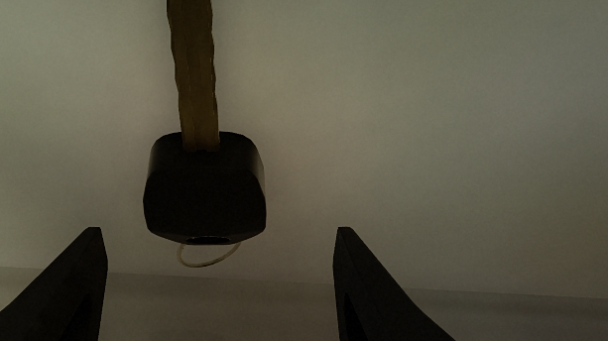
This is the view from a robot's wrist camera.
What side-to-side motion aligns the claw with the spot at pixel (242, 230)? right by 0.6 centimeters
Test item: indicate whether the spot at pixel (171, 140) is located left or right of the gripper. left
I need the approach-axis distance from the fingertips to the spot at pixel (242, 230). 0.5 centimeters
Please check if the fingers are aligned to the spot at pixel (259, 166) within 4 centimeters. yes
